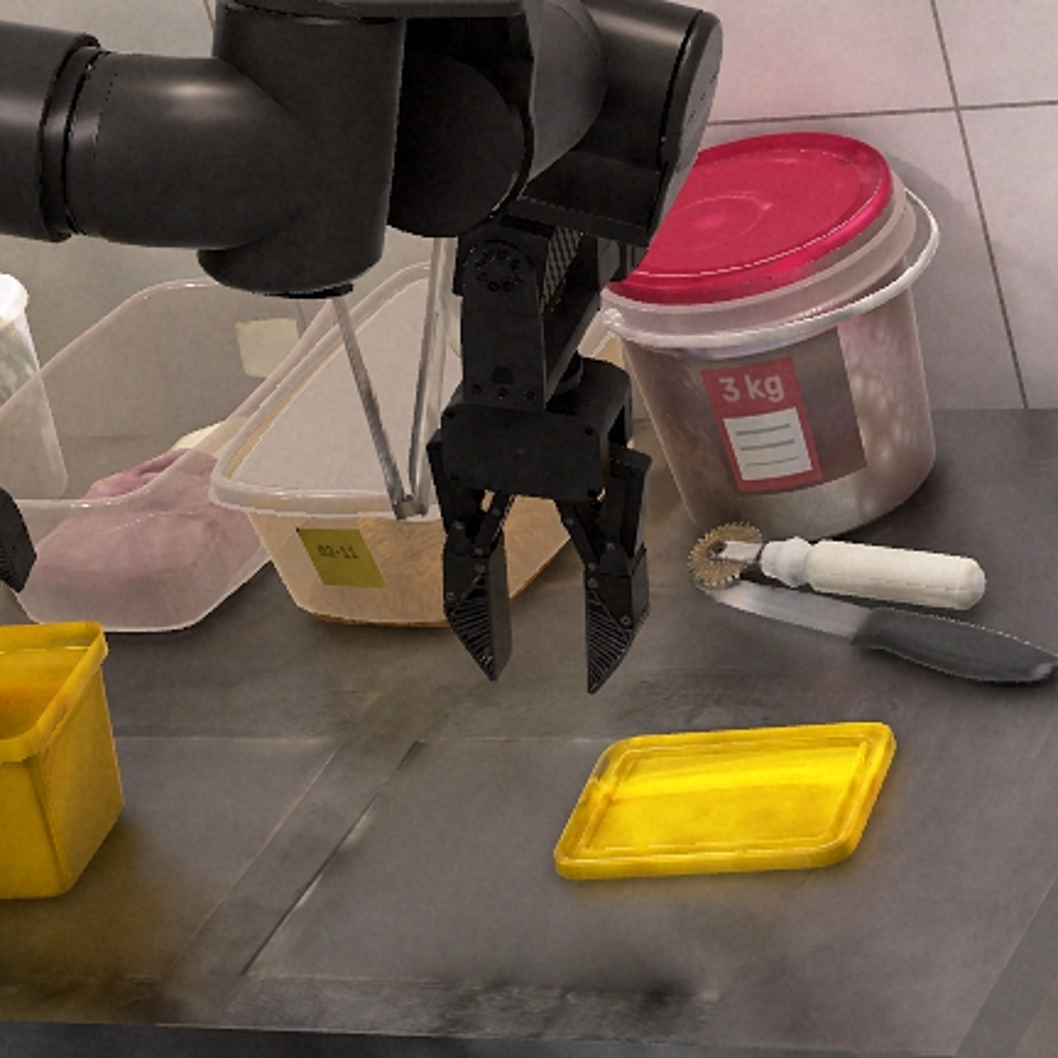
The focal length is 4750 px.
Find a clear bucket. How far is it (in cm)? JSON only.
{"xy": [757, 397], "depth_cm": 252.8}
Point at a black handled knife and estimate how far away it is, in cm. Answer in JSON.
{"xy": [919, 642], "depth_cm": 243.8}
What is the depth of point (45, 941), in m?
2.42
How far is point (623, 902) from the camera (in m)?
2.32
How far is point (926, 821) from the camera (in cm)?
231.3
